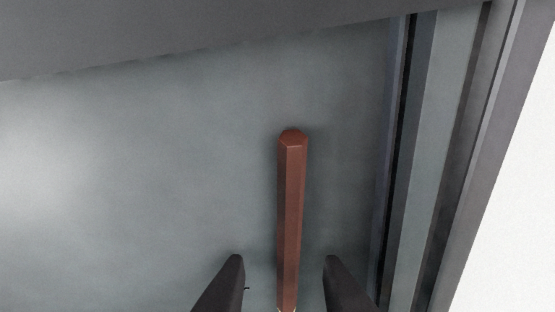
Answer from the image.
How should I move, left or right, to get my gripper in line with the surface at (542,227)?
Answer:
I'd say right.
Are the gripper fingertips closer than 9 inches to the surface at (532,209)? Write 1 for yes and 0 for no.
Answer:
1
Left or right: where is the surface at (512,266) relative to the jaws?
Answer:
Easy: right.
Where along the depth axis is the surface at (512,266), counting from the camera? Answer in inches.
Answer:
7.9 inches from the camera.
